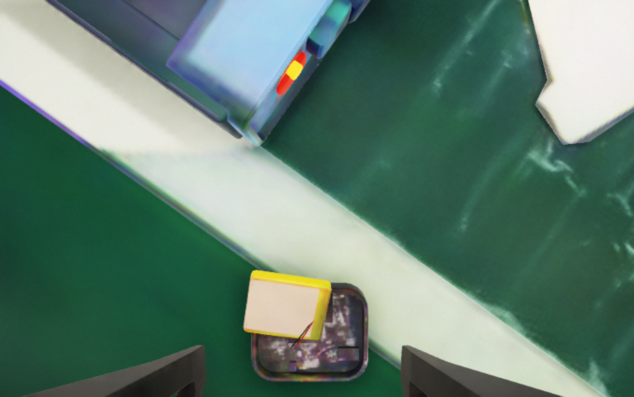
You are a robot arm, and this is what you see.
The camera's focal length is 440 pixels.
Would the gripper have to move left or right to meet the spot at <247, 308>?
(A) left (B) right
A
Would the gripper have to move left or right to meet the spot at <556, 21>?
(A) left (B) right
B
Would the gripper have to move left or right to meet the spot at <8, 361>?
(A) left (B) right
A
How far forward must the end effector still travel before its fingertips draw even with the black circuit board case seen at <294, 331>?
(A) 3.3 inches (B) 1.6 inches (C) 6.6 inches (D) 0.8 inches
D
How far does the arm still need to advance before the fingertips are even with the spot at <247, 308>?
0.7 inches
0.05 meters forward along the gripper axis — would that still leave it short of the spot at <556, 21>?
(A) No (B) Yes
B
